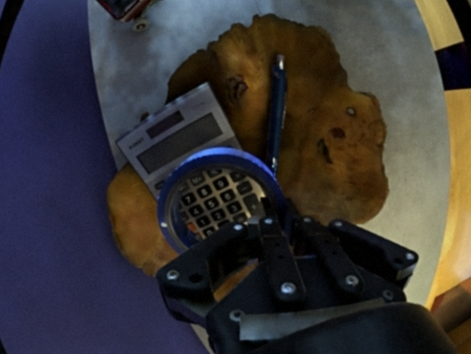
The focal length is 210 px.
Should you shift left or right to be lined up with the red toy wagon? Left
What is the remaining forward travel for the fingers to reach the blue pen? 38 millimetres
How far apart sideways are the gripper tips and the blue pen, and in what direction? Right: 6 millimetres
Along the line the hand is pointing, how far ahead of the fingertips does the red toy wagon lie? 66 millimetres
